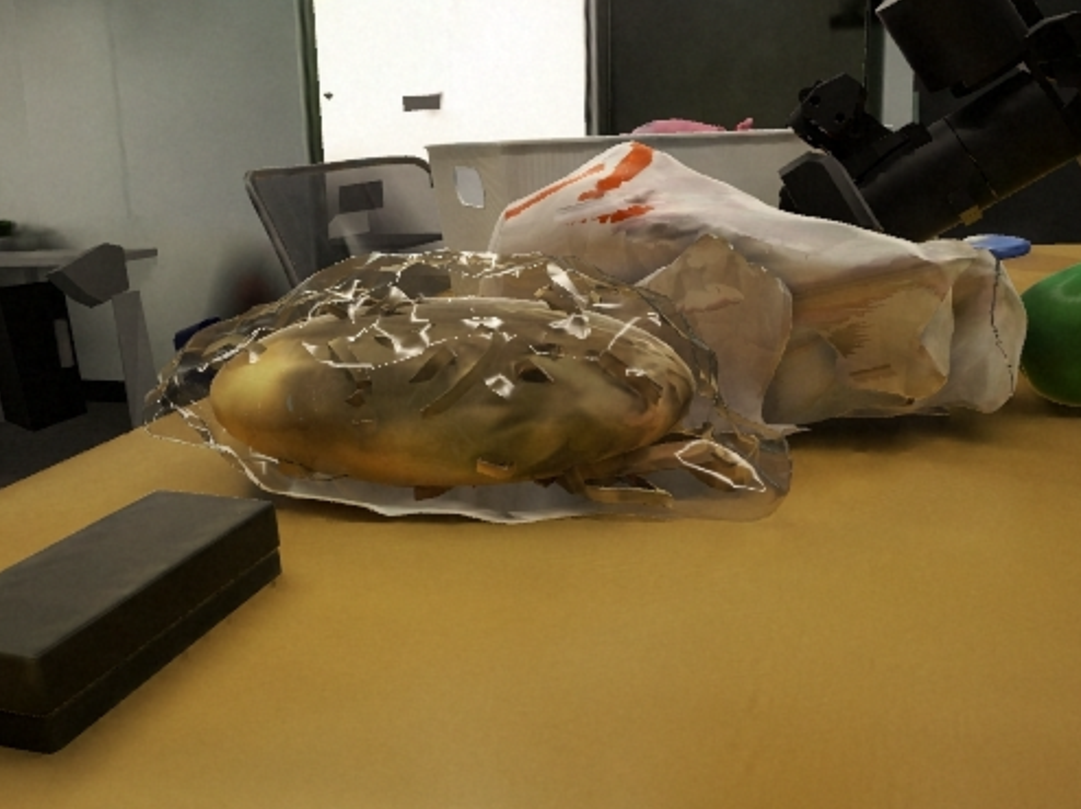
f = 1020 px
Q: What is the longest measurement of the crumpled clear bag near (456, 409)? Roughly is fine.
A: About 0.24 meters
